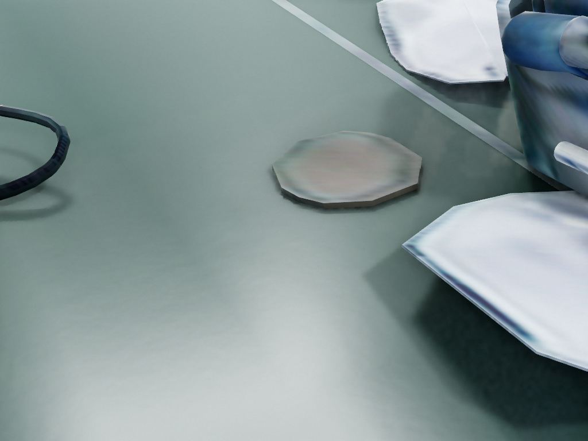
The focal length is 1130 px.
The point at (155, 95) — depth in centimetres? approximately 42.5 cm
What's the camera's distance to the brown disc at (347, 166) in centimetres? approximately 36.4 cm
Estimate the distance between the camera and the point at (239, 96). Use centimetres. approximately 42.1 cm
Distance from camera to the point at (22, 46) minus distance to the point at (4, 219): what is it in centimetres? approximately 12.5 cm
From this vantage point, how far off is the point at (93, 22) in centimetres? approximately 49.5 cm
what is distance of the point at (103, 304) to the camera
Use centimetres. approximately 30.7 cm
